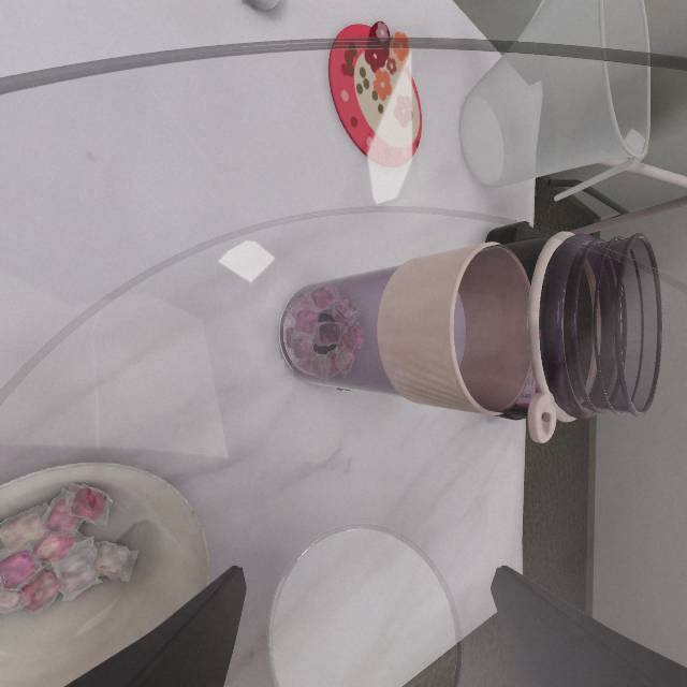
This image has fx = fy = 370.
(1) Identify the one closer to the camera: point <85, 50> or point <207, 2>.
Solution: point <85, 50>
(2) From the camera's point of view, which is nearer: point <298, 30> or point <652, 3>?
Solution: point <298, 30>
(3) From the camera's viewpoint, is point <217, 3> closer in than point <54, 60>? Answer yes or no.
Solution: no
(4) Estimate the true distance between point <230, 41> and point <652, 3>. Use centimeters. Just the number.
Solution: 175.8
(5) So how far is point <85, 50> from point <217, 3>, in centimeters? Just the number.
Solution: 9.5
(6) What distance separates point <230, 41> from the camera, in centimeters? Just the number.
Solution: 24.3
